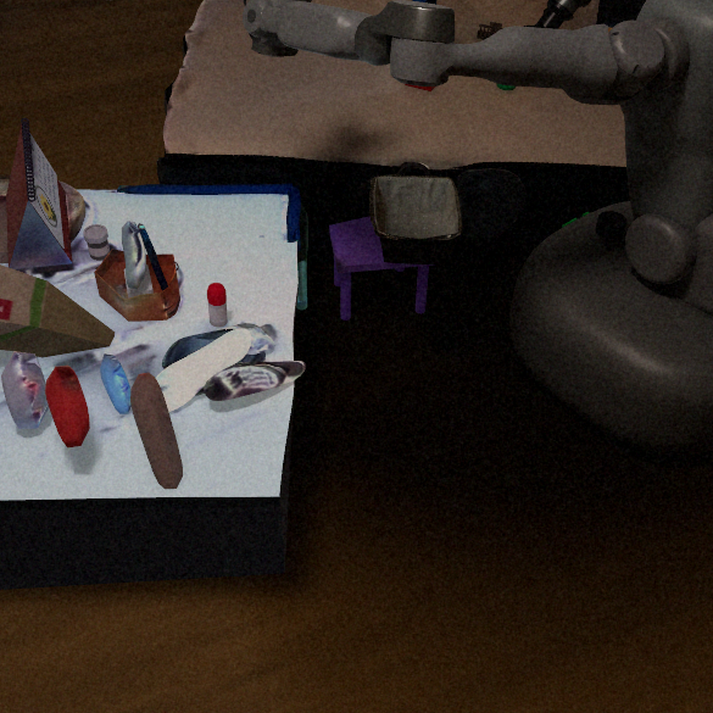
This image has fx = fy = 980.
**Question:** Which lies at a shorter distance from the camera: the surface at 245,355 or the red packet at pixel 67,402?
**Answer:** I'd say the red packet at pixel 67,402.

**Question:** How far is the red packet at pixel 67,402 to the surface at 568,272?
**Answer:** Straight line: 1.01 m.

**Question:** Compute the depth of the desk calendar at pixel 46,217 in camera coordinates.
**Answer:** The desk calendar at pixel 46,217 sits about 1.84 m away.

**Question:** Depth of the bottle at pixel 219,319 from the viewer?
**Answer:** About 1.79 m.

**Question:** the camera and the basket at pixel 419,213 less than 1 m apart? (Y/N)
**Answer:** N

